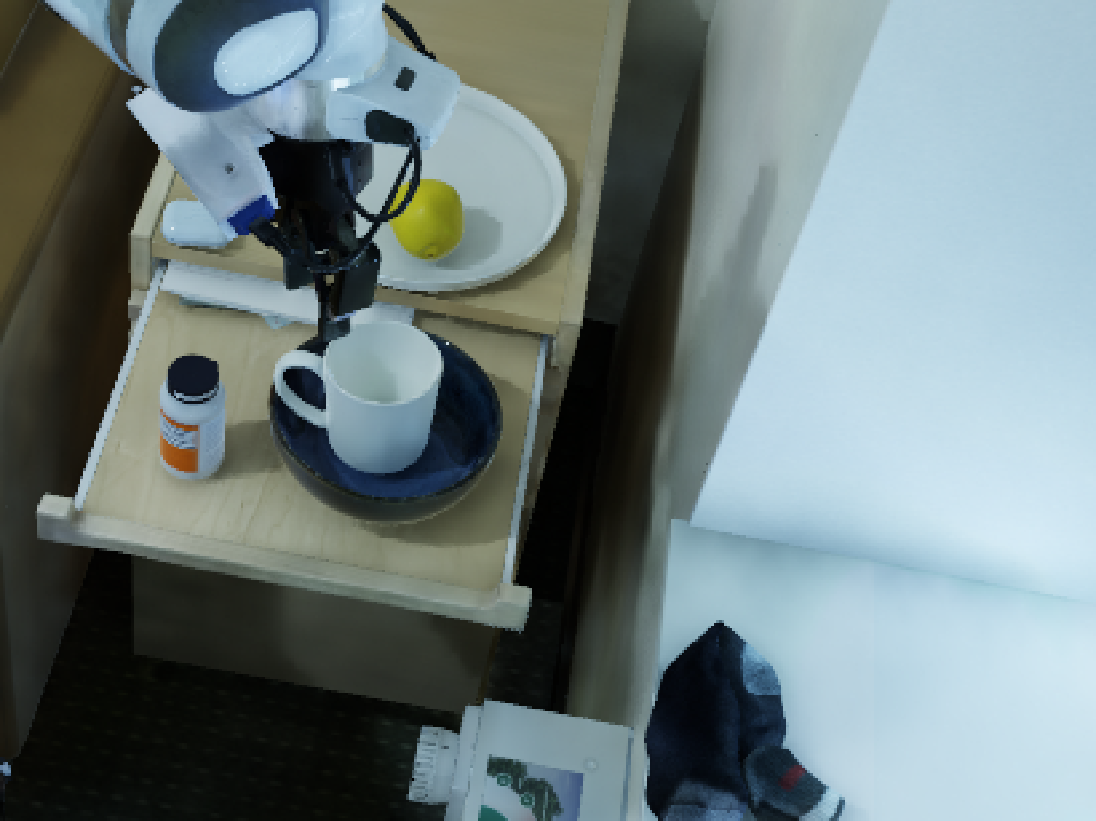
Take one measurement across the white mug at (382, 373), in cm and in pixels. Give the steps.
True span ≈ 11.0 cm
Endpoints: (326, 430), (424, 331)
Span in pixels = √((424 - 326)² + (430 - 331)²) = 139 px
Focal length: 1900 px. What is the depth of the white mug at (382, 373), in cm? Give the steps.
Depth = focal length × true span / span in pixels = 1900 × 11.0 / 139 = 150.4 cm
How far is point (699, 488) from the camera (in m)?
1.444
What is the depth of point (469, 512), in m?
1.533
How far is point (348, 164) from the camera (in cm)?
119.1
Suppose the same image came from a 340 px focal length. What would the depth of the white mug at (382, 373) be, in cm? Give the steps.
Depth = focal length × true span / span in pixels = 340 × 11.0 / 139 = 26.9 cm
